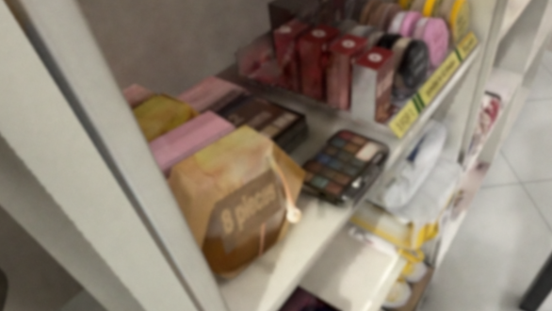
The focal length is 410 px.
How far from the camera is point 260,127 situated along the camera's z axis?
461 mm

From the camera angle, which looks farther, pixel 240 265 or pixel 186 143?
pixel 240 265

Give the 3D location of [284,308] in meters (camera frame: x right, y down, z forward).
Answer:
(0.017, 0.235, 0.607)

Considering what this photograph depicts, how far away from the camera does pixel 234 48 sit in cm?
62.9

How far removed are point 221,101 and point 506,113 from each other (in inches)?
43.57

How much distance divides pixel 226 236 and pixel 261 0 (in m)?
0.43

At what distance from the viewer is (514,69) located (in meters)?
1.18

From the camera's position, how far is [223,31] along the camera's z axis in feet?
1.99

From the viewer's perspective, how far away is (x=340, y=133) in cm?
47.2

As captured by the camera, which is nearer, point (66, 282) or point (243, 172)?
point (243, 172)

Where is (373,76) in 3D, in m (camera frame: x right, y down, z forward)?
(0.112, -0.083, 0.450)

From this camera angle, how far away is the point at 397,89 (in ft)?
1.79

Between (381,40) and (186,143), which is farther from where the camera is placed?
(381,40)

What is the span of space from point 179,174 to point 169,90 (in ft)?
0.96

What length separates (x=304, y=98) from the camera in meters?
0.54

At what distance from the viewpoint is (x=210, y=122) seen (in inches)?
13.13

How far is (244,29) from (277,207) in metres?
0.36
